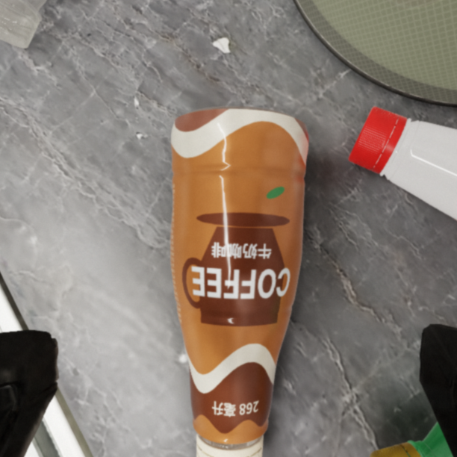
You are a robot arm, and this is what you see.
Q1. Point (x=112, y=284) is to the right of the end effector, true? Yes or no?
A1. no

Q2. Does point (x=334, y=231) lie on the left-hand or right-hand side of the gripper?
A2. right

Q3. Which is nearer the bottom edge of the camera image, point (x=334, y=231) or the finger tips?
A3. the finger tips

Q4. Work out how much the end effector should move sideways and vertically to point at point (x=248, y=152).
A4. right 0cm, up 5cm

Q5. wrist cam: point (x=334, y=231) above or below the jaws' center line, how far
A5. up 1cm

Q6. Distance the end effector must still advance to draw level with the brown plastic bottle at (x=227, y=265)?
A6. 6cm

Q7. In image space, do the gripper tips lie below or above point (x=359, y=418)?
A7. above

